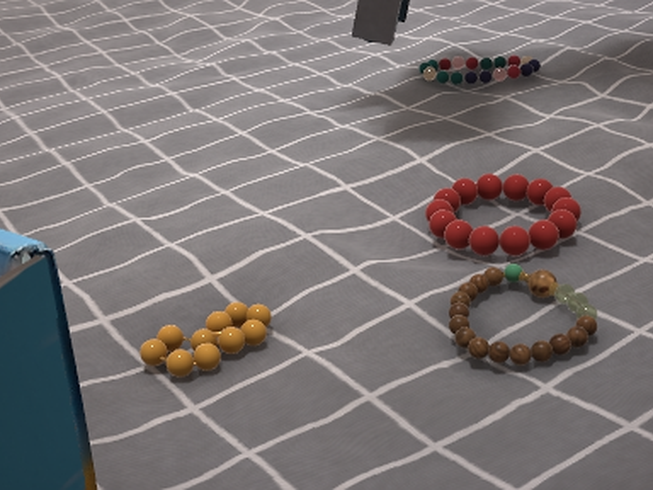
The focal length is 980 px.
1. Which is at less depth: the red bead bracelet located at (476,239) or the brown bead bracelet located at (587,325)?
the brown bead bracelet
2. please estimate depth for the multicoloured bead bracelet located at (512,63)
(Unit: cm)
~66.5 centimetres
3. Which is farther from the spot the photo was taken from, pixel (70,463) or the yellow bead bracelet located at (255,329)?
the yellow bead bracelet located at (255,329)
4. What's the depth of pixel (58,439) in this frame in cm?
~24.0 centimetres
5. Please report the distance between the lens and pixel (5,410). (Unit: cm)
~22.3 centimetres
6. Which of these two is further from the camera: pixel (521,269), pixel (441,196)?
pixel (441,196)
